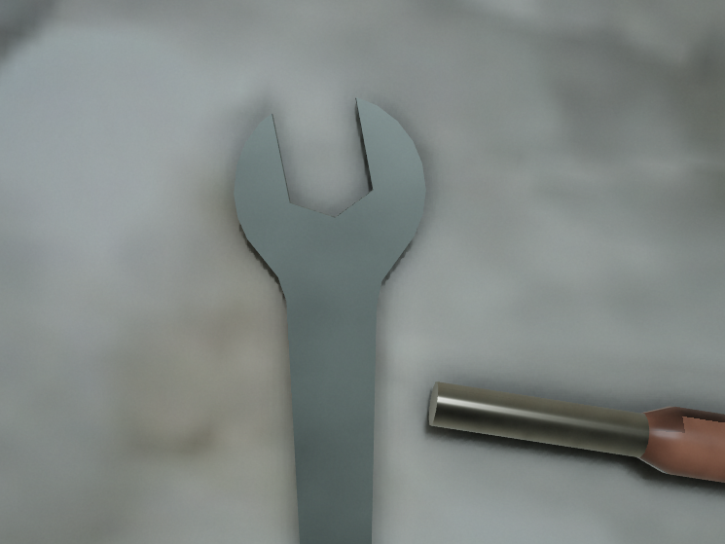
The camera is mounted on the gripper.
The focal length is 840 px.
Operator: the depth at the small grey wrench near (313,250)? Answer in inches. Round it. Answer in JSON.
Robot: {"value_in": 4}
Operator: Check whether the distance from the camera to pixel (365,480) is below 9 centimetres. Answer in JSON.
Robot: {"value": false}
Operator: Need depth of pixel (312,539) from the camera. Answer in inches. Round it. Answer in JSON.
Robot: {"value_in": 5}
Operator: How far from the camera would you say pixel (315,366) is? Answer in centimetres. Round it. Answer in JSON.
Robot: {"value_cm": 11}
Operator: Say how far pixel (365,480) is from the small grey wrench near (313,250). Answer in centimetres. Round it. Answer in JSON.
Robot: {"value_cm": 3}
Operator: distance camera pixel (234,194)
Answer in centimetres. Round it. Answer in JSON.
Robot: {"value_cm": 11}
